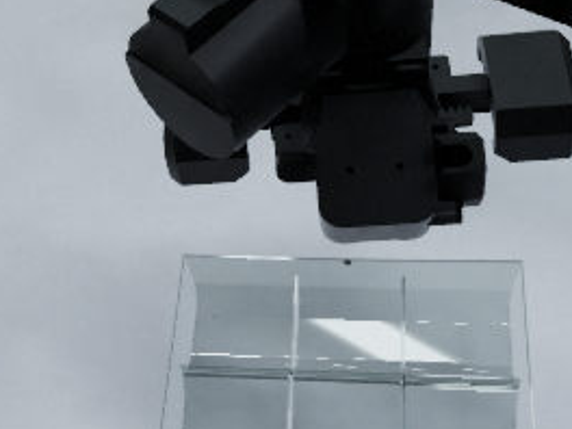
In this image, the depth of pixel (165,109) is roughly four hundred eight millimetres.
Measured in 3D, the distance from pixel (326,53) to pixel (440,217) is ninety-two millimetres.
Depth-wise, of pixel (326,53) and pixel (178,152), the nearer is pixel (326,53).
In this image, the depth of pixel (440,217) is roughly four hundred forty-nine millimetres.
